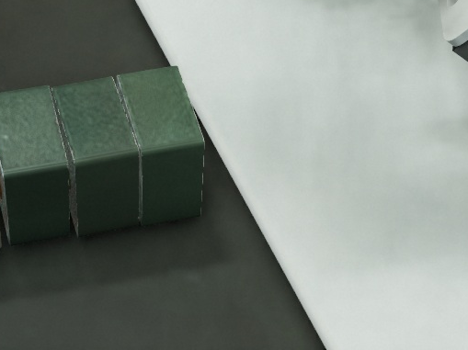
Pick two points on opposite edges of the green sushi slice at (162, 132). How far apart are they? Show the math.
True size ~ 5.1 cm
Edges: (152, 69), (178, 220)
Size in the image = sqrt((178 - 152)**2 + (220 - 69)**2) = 153 px
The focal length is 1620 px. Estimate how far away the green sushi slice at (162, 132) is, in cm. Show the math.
Depth = focal length * true size / size in the image = 1620 * 5.1 / 153 = 54.0 cm
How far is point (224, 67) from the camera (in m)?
0.588
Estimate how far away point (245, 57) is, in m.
0.593
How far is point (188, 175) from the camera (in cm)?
52.7
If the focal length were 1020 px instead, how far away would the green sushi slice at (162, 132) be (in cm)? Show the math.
Depth = focal length * true size / size in the image = 1020 * 5.1 / 153 = 34.0 cm
